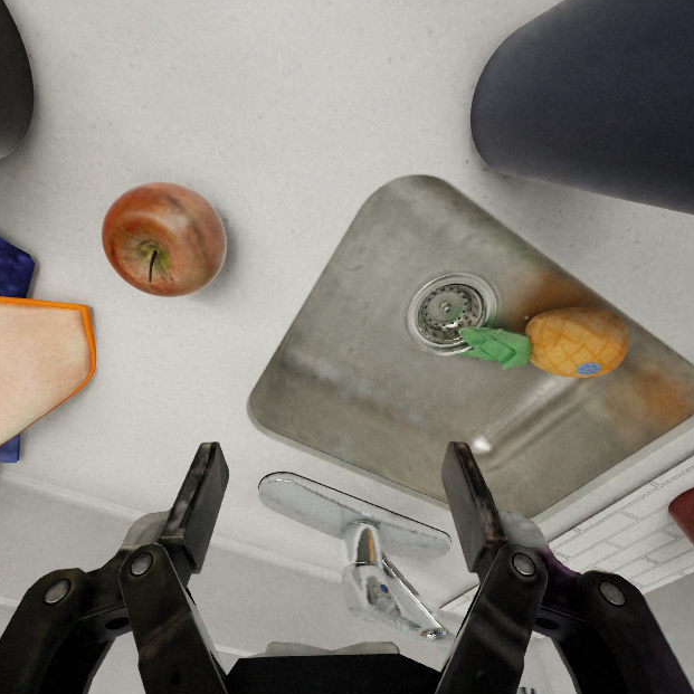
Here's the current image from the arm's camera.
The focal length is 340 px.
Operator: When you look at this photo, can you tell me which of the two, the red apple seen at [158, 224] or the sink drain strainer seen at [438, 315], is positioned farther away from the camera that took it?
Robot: the sink drain strainer
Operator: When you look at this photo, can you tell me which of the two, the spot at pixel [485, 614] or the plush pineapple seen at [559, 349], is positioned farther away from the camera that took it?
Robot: the plush pineapple seen at [559, 349]
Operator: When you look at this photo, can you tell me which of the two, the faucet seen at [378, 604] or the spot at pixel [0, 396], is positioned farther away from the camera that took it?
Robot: the faucet seen at [378, 604]
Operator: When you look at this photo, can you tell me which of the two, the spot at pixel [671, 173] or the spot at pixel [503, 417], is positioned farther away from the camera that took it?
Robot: the spot at pixel [503, 417]
